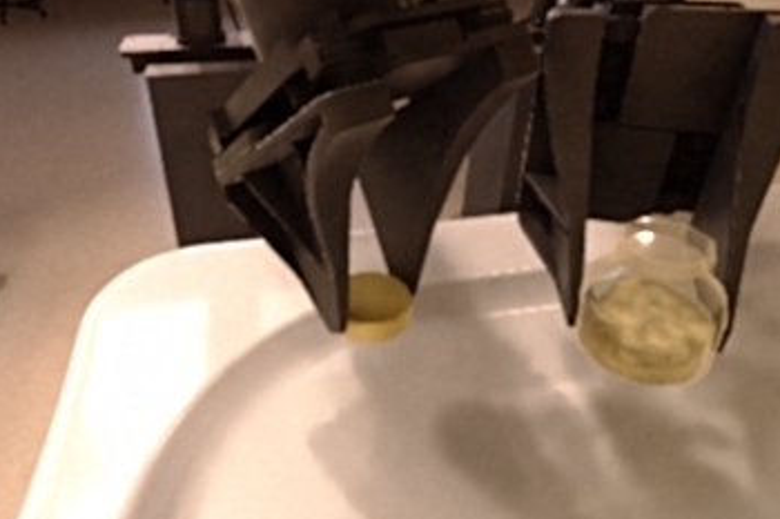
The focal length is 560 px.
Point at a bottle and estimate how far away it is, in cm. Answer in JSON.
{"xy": [651, 339], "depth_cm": 18.5}
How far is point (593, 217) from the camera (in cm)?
27.4
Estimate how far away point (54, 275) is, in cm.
185.3
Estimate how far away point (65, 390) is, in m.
0.251
